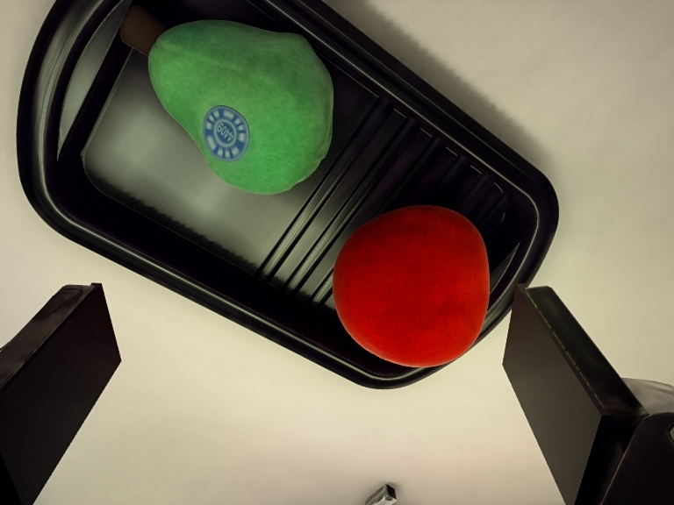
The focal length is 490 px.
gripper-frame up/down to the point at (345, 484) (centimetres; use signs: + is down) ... +26
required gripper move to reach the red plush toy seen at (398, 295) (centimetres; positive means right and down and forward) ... +3, +5, +8
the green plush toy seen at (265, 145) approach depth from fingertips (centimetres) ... 8
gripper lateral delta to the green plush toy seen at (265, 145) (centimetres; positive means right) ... -2
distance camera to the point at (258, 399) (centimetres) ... 32
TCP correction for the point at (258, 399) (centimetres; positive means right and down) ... -5, +17
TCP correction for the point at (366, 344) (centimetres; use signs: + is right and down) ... +2, +8
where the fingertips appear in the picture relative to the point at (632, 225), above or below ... below
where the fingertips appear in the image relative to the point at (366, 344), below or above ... above
